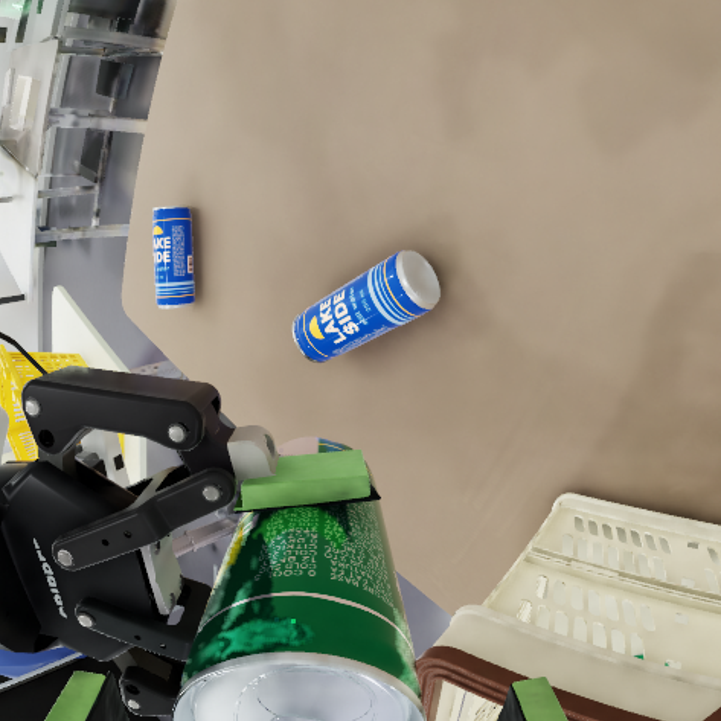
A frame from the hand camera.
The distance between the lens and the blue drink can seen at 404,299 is 35.9 cm.
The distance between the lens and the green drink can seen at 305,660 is 7.1 cm.
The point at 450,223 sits 37.6 cm from the camera.
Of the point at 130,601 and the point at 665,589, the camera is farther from the point at 665,589.
